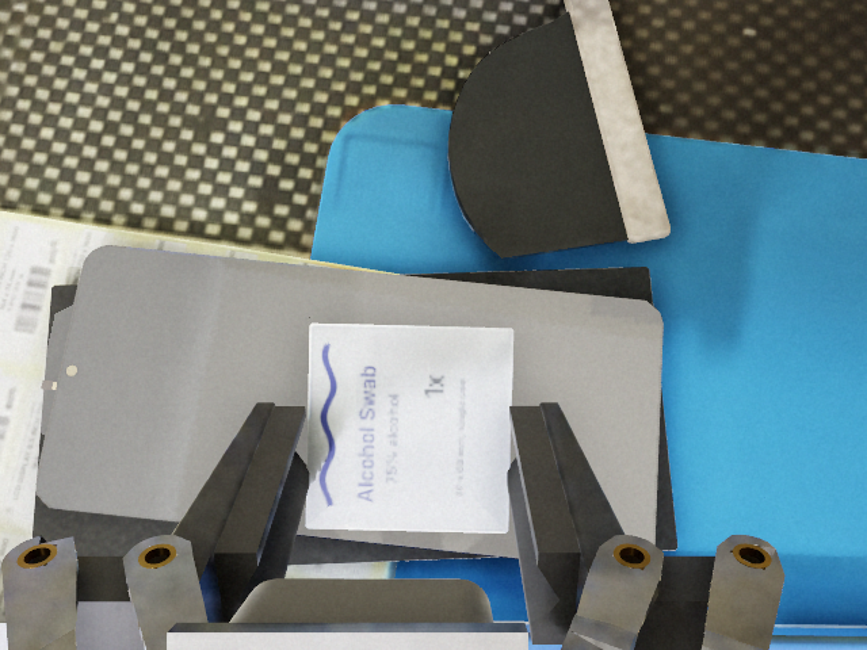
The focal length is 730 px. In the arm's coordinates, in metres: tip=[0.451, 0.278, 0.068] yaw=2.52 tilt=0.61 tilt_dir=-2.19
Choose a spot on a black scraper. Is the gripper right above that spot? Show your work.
Black scraper: at (535, 109)
Where the gripper would land: (410, 440)
Gap right in the image ≈ 0.038 m
Gap up in the image ≈ 0.100 m
Image right, in the arm's axes = (cos(yaw), sin(yaw)) = (cos(2.52), sin(2.52)) = (-0.813, 0.582)
Image up, in the arm's axes = (-sin(yaw), cos(yaw)) = (-0.582, -0.813)
Move = gap right × image right + gap up × image up = 0.038 × (-0.813, 0.582) + 0.100 × (-0.582, -0.813) = (-0.089, -0.059) m
New position = tip + move = (0.451, 0.278) + (-0.089, -0.059) = (0.362, 0.219) m
Length of the move = √((-0.089)² + (-0.059)²) = 0.107 m
Lined up (within 0.02 m)? 0.107 ≥ 0.02, so no
